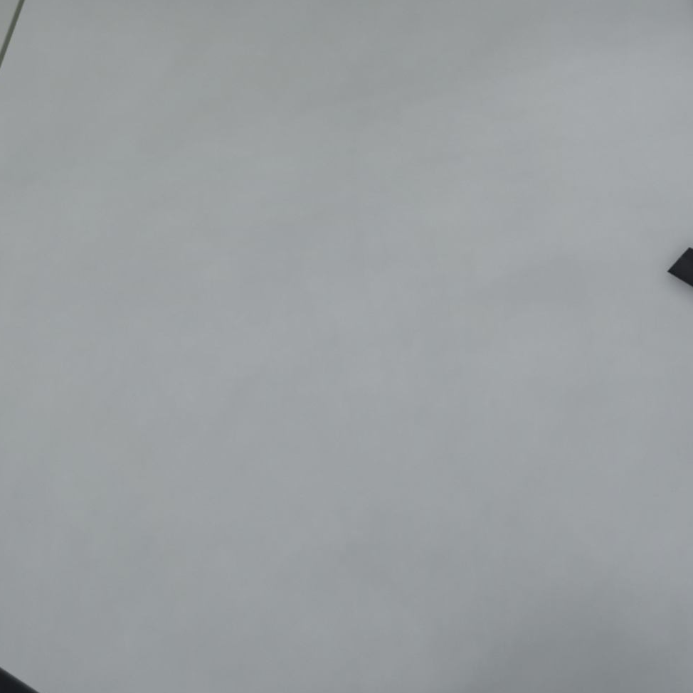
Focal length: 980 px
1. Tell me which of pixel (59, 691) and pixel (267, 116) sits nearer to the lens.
Pixel (59, 691).
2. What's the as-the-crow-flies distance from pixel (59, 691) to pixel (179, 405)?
17.5 cm.
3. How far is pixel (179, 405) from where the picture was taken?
59.7 cm.
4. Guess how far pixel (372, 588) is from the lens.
49.0 cm.
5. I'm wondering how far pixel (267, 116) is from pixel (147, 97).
12.8 cm.
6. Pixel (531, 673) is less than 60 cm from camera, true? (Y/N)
Y.
